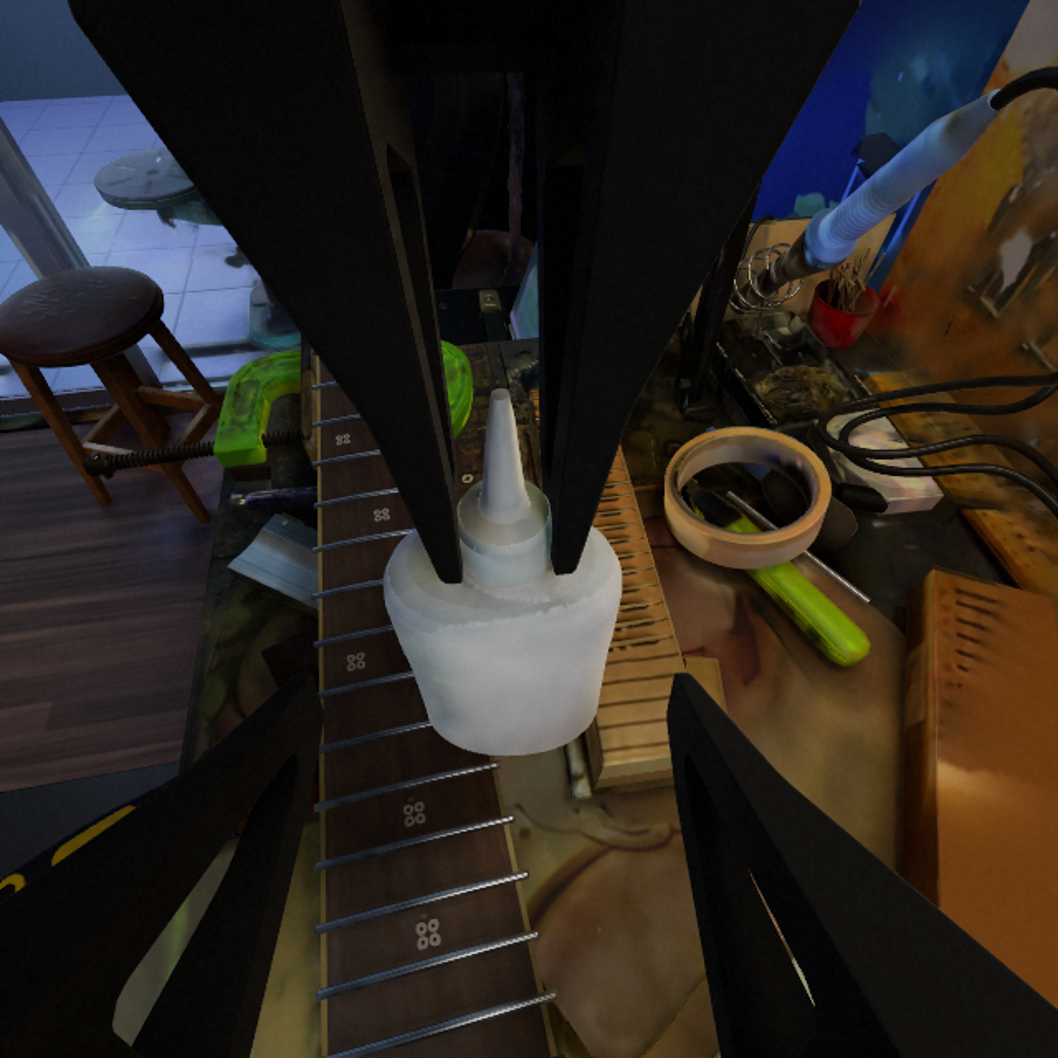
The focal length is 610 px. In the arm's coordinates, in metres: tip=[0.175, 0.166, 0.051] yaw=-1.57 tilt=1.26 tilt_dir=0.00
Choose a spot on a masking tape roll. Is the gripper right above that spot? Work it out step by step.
Masking tape roll: at (708, 455)
Spot straight below the gripper: (498, 732)
Error right in the image ≈ 0.124 m
Error up in the image ≈ 0.227 m
Image right, in the arm's axes = (cos(yaw), sin(yaw)) = (cos(-1.57), sin(-1.57)) = (0.001, -1.000)
Image up, in the arm's axes = (-sin(yaw), cos(yaw)) = (1.000, 0.001)
Move = error right × image right + error up × image up = 0.124 × (0.001, -1.000) + 0.227 × (1.000, 0.001) = (0.227, -0.124) m
Target = tip + move = (0.175, 0.166) + (0.227, -0.124) = (0.402, 0.042) m
Distance to move = √(0.227² + (-0.124)²) = 0.259 m
Lined up (within 0.02 m)? 0.259 ≥ 0.02, so no
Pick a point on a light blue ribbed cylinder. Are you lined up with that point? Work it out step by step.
Light blue ribbed cylinder: at (835, 235)
Spot straight below the gripper: (498, 732)
Error right in the image ≈ 0.186 m
Error up in the image ≈ 0.304 m
Image right, in the arm's axes = (cos(yaw), sin(yaw)) = (cos(-1.57), sin(-1.57)) = (0.001, -1.000)
Image up, in the arm's axes = (-sin(yaw), cos(yaw)) = (1.000, 0.001)
Move = error right × image right + error up × image up = 0.186 × (0.001, -1.000) + 0.304 × (1.000, 0.001) = (0.304, -0.186) m
Target = tip + move = (0.175, 0.166) + (0.304, -0.186) = (0.479, -0.020) m
Distance to move = √(0.304² + (-0.186)²) = 0.356 m
Lined up (within 0.02 m)? 0.356 ≥ 0.02, so no
